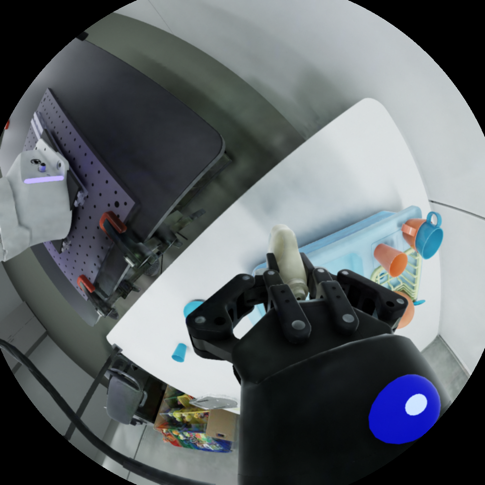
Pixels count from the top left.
Aiming the tool tip at the orange cup at (x=408, y=232) without moving forward requires 21 cm right and 2 cm up.
Your fingertips get to the yellow-green dish rack at (x=376, y=270) if you move the hand 19 cm right, 6 cm down and 8 cm forward.
The TCP must translate sideways to align with the blue cup at (x=426, y=234), by 23 cm right.
Measured from the fingertips, the orange tumbler is 18 cm away.
Along the tool axis, the orange cup at (x=408, y=232) sits beyond the tool tip by 4 cm.
In the camera picture, the jaws need to travel toward the blue cup at (x=426, y=234) by going up.
